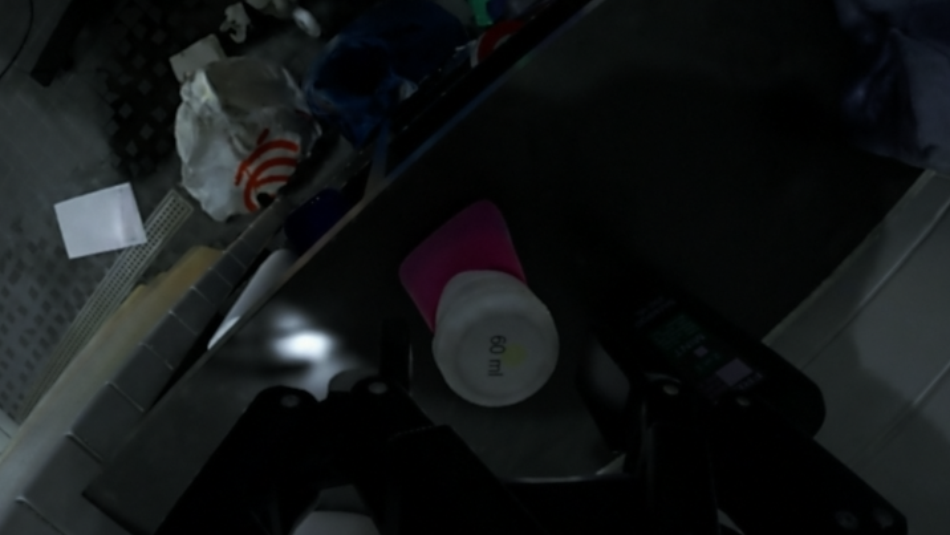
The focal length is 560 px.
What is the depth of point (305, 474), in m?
0.11
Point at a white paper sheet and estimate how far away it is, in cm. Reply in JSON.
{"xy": [109, 215], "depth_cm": 115.6}
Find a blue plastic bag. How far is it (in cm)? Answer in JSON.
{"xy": [376, 71], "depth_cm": 95.0}
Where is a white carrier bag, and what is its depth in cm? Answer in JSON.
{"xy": [251, 149], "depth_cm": 90.8}
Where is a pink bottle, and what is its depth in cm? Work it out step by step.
Pixel: (450, 274)
Edges: (433, 333), (527, 287)
Size in pixels = sqrt((527 - 433)**2 + (333 - 287)**2) = 105 px
Actual size ~ 3.4 cm
Depth = focal length * actual size / size in pixels = 560 * 3.4 / 105 = 18.1 cm
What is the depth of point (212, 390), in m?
0.29
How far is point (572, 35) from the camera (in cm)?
22.4
